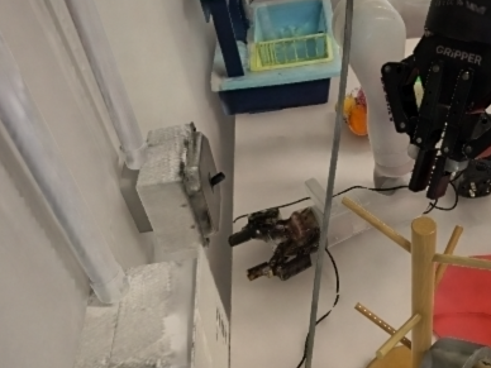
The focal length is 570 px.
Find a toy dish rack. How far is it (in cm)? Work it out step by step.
Position in the image: (254, 67)
Edge pixels: (250, 58), (331, 47)
Span in the image = √((331 - 250)² + (58 - 47)²) = 82 px
True span ≈ 18.3 cm
Depth = focal length × true span / span in the image = 570 × 18.3 / 82 = 127.2 cm
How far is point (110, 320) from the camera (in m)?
0.462
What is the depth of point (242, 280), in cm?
96.8
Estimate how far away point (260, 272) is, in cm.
92.1
